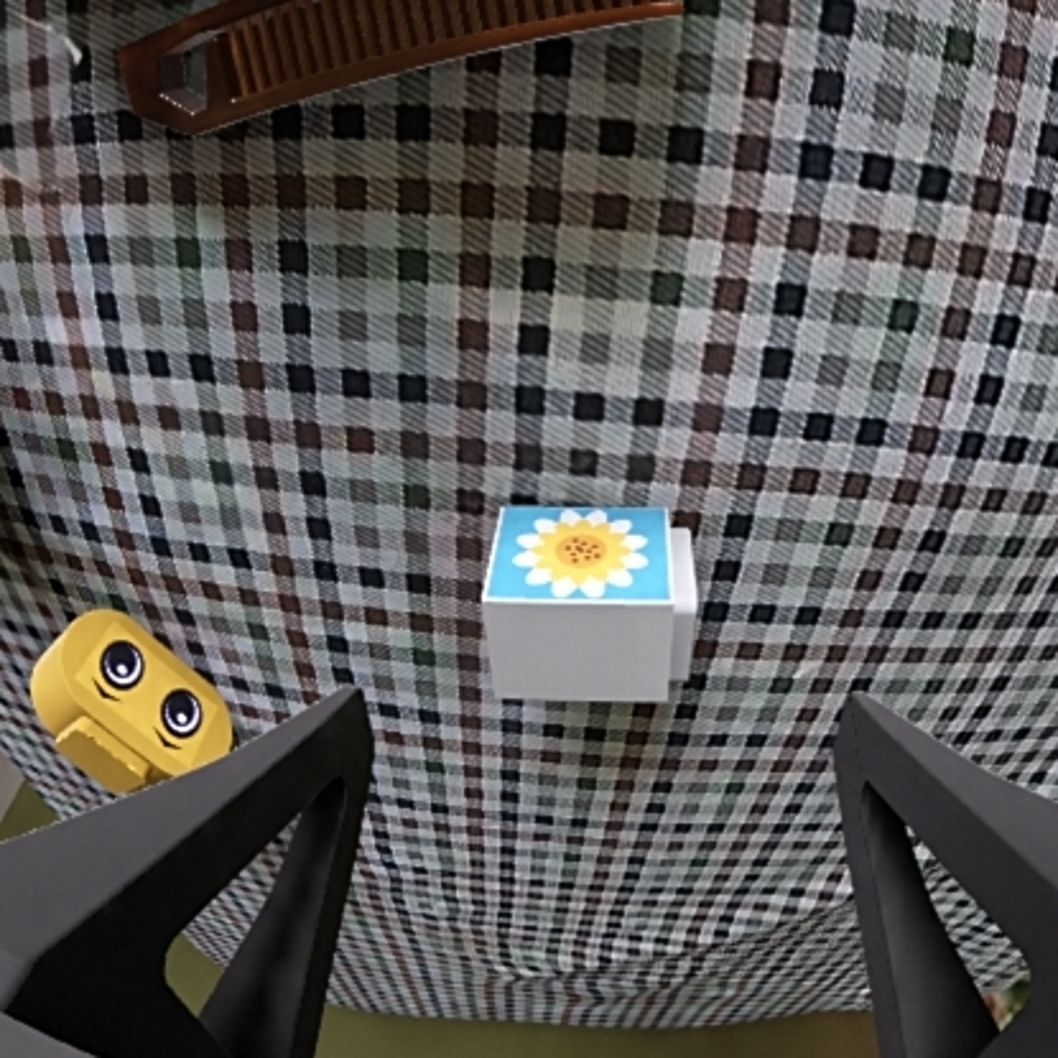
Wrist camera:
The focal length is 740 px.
### Determine the physical width of the white toy brick at <618, 625>.
4.4 centimeters

### How much is the distance from the yellow toy brick at <85, 684> to the white toy brick at <618, 625>?
15.9 centimeters

